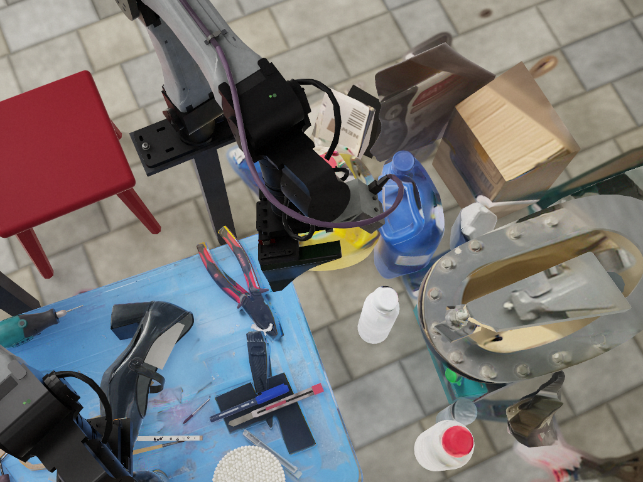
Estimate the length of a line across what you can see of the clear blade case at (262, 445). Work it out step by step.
Physical span ~ 9.6 cm
Endpoints: (243, 432), (296, 470)
Span in the image = sqrt((296 - 243)**2 + (470 - 432)**2) = 65 px
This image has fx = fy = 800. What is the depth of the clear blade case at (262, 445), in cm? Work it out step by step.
Depth = focal length * physical span / span in the image = 800 * 9.6 / 65 = 118.2 cm
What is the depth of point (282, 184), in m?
0.902
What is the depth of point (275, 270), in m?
0.988
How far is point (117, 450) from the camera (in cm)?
95.6
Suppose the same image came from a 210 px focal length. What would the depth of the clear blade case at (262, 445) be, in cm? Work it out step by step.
Depth = focal length * physical span / span in the image = 210 * 9.6 / 65 = 31.0 cm
